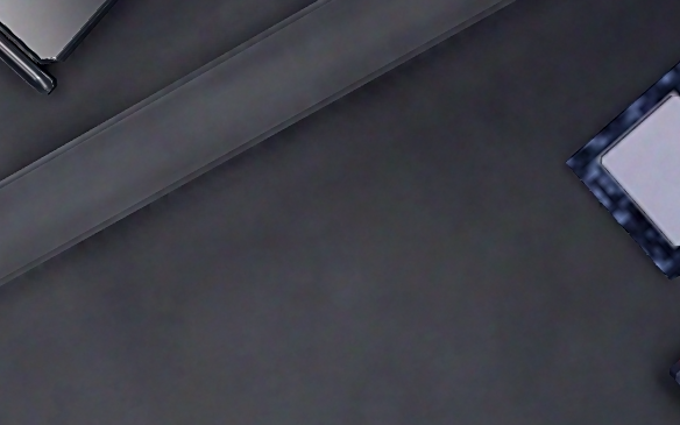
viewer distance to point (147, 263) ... 0.205 metres.
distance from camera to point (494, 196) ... 0.205 metres.
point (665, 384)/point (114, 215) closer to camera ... Point (114, 215).
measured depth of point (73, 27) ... 0.195 metres.
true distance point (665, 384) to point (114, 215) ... 0.099 metres.
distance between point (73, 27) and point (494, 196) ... 0.075 metres.
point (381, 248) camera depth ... 0.206 metres.
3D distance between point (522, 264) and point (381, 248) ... 0.024 metres.
